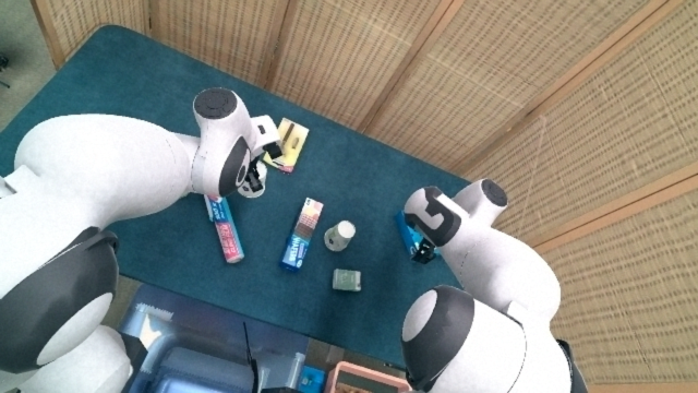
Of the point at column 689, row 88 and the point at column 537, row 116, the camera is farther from the point at column 537, row 116.
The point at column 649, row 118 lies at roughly 1.10 m from the camera.
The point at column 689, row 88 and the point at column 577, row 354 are 0.82 m apart.
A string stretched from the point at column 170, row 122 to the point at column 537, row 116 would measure 1.28 m.
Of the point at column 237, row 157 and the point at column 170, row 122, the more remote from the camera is the point at column 170, row 122.
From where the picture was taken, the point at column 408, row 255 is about 1.24 m away.
